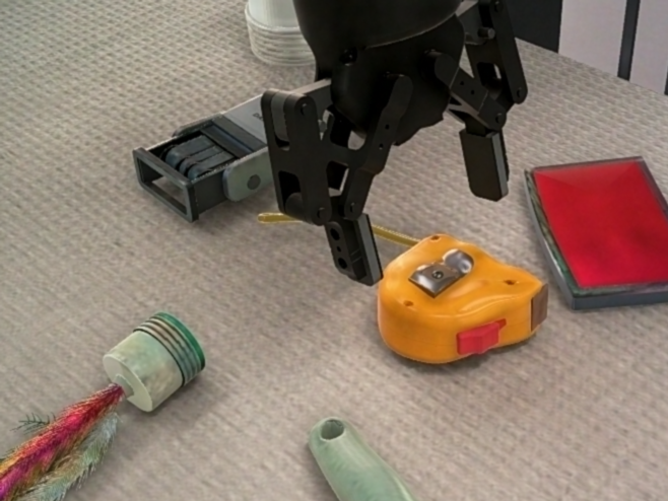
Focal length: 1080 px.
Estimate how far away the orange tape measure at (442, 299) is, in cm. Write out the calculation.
True size ~ 8.9 cm
Endpoints: (378, 290), (547, 314)
Apparent size = sqrt((547 - 378)**2 + (314 - 290)**2) = 171 px
Depth = focal length * true size / apparent size = 1080 * 8.9 / 171 = 56.2 cm
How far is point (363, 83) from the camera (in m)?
0.48
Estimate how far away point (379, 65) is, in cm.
47.9
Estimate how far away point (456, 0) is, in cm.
46.8
